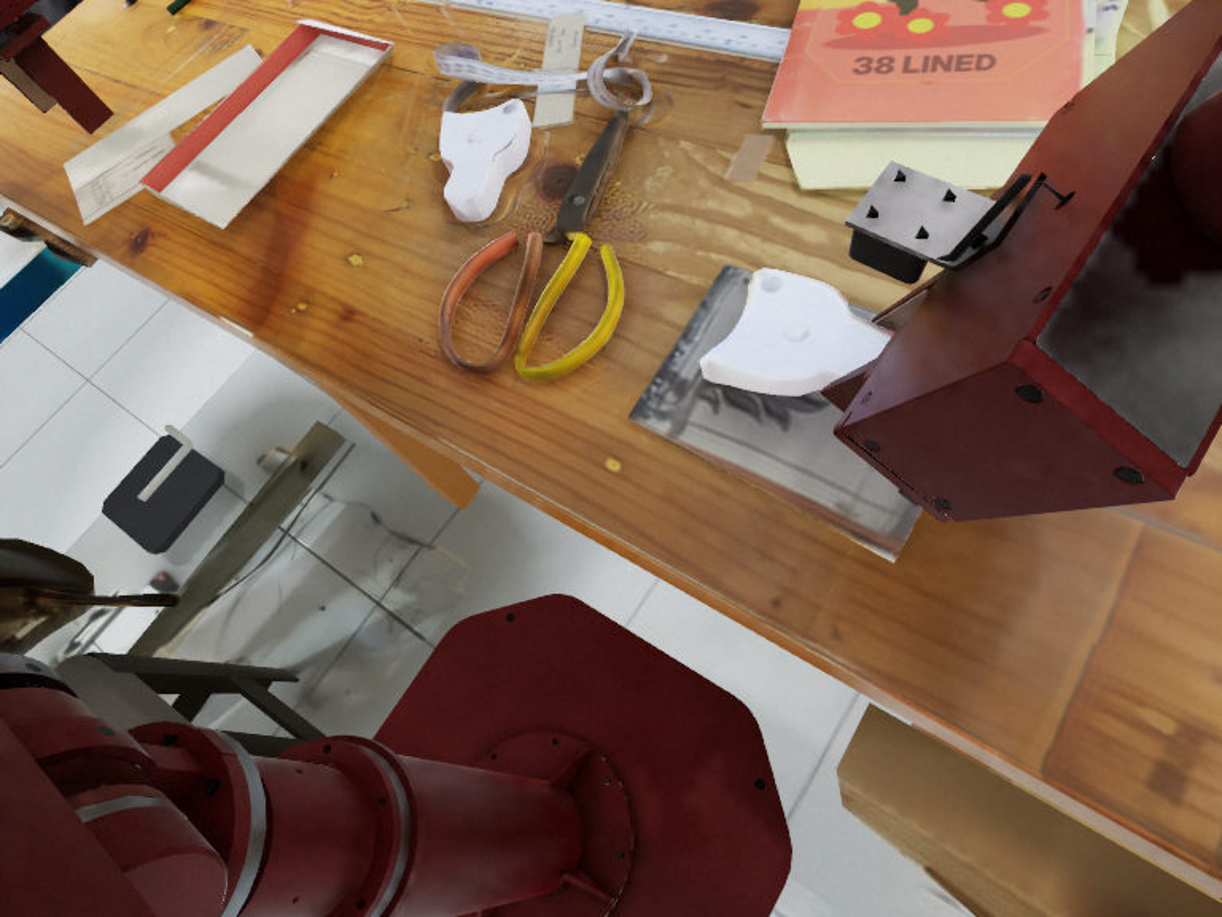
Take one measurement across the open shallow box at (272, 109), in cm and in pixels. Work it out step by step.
Actual span ~ 19.1 cm
Edge pixels: (179, 207), (349, 30)
Span in the image = sqrt((349 - 179)**2 + (207 - 30)**2) = 245 px
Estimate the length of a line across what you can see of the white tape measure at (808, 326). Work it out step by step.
Actual span ~ 5.4 cm
Edge pixels: (769, 393), (833, 286)
Span in the image = sqrt((833 - 769)**2 + (393 - 286)**2) = 125 px
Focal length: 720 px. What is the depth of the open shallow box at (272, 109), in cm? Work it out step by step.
Depth = focal length * actual span / span in the image = 720 * 19.1 / 245 = 56.1 cm
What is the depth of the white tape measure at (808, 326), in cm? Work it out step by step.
Depth = focal length * actual span / span in the image = 720 * 5.4 / 125 = 31.1 cm
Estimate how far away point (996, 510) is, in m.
0.183
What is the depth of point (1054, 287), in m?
0.142
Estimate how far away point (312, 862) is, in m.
0.431
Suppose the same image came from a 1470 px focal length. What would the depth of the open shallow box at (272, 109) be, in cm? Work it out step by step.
Depth = focal length * actual span / span in the image = 1470 * 19.1 / 245 = 114.6 cm
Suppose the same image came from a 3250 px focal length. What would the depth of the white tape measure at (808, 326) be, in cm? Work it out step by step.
Depth = focal length * actual span / span in the image = 3250 * 5.4 / 125 = 140.4 cm
